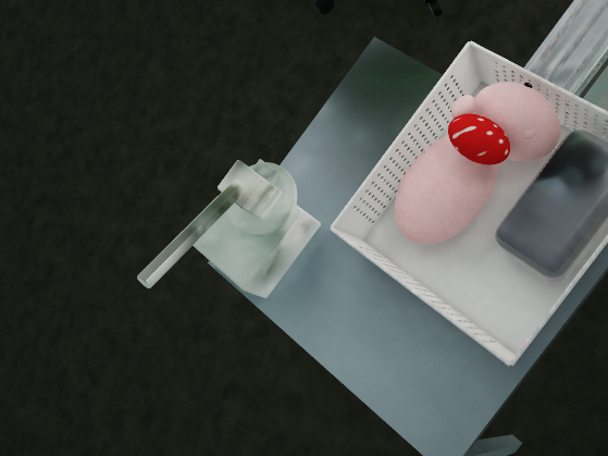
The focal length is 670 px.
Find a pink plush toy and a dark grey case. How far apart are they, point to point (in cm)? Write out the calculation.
Pink plush toy: at (468, 156), depth ≈ 90.7 cm
Dark grey case: at (587, 206), depth ≈ 86.4 cm
Offset in the image plane ≈ 16.2 cm
Depth offset = 90.7 − 86.4 = 4.3 cm
Straight-line distance = √(offset in the image plane² + depth offset²) = √(16.2² + 4.3²) = 16.8 cm
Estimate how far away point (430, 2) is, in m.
1.941
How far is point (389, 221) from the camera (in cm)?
104.9
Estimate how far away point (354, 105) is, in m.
1.129
